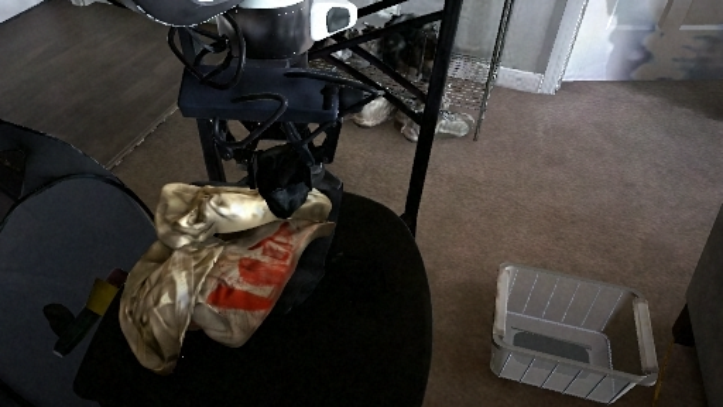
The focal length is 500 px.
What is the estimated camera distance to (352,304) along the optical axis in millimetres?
734

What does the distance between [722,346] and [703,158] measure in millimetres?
1095

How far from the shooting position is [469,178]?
5.543ft

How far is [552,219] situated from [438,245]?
0.387m

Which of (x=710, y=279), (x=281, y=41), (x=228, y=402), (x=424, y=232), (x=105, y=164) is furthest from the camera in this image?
(x=105, y=164)

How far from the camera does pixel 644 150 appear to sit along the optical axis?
1.830 metres

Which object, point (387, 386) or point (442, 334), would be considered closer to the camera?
point (387, 386)

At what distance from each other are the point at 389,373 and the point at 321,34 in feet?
1.433

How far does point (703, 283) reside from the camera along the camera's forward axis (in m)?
1.082

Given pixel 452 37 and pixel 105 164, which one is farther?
pixel 105 164

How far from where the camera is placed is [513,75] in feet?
6.843

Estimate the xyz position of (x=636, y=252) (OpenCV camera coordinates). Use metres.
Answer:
(0.805, 0.143, 1.464)

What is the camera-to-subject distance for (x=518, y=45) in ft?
6.615

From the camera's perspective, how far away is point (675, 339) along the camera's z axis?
4.056 feet

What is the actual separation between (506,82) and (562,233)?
2.804 ft

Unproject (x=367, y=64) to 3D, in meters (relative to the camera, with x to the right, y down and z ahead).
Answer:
(0.025, -0.545, 1.955)

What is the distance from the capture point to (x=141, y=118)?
6.245 ft
